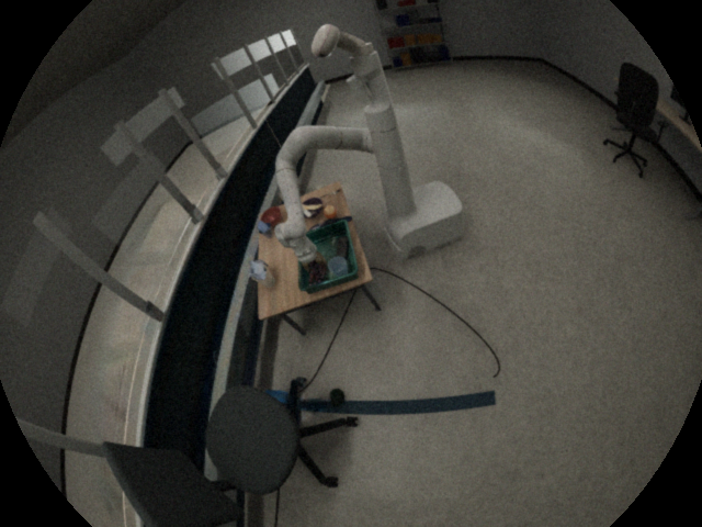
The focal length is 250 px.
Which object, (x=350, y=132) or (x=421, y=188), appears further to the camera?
(x=421, y=188)

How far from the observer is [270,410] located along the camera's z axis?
85.4 cm

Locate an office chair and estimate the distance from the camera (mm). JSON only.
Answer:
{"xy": [244, 422], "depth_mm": 845}

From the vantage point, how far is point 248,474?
2.320ft

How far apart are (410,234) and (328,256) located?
0.520 m

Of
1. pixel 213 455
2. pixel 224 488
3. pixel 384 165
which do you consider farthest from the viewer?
pixel 384 165

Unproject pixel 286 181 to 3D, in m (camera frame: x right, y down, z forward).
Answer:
(-0.270, -0.343, 1.010)

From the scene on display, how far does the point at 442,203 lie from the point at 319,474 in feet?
5.571

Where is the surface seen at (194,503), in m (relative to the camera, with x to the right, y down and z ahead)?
(-0.494, 0.758, 0.434)

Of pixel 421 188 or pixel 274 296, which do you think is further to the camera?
pixel 421 188

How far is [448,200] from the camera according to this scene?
149.3cm

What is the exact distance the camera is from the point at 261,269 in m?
1.206

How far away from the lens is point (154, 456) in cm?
54.1

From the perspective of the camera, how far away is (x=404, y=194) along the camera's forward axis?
133.6 cm

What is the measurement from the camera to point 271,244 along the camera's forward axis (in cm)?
145.8

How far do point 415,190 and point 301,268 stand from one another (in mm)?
943

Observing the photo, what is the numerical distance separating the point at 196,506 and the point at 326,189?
1.729 m

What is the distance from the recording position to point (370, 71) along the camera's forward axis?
2.662 ft
